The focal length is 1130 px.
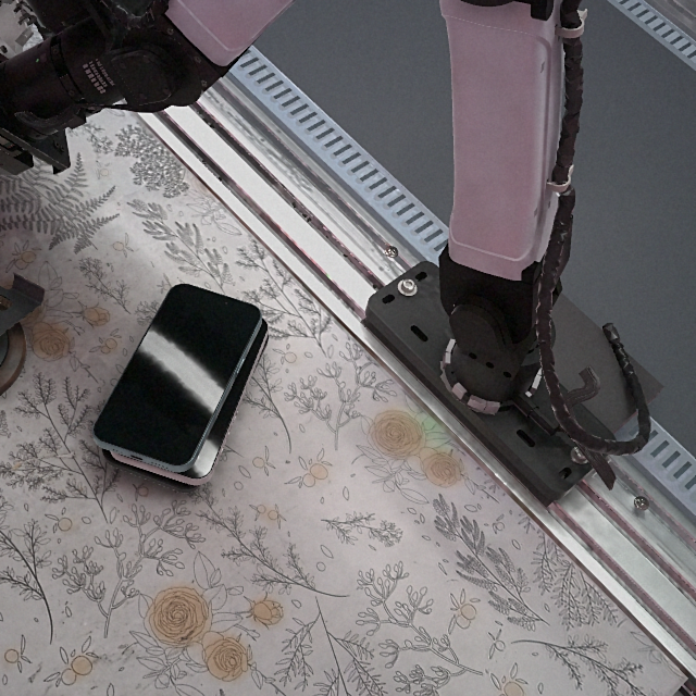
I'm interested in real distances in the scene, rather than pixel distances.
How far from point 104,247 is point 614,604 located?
0.452 m

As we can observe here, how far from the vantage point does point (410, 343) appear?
81.8 centimetres

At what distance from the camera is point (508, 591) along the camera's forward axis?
0.759m

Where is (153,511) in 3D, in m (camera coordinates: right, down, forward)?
(-0.129, 0.109, 0.749)

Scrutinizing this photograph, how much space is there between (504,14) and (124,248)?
0.408 meters

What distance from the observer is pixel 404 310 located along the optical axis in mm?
833

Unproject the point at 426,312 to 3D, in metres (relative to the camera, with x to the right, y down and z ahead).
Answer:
(0.058, -0.026, 0.835)

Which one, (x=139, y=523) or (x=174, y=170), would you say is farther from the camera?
(x=174, y=170)

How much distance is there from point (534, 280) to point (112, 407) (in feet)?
0.951

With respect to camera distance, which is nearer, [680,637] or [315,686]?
[315,686]

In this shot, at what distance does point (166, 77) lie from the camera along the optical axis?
0.673 metres

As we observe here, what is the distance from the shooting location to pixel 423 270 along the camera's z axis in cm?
85.6

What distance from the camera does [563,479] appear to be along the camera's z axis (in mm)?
779

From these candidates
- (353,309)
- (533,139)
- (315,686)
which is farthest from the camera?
(353,309)

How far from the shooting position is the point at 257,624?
0.719m

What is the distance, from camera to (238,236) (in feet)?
2.891

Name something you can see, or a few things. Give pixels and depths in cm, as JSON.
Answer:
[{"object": "phone", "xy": [176, 357], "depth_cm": 78.0}]

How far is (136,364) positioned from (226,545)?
0.138 m
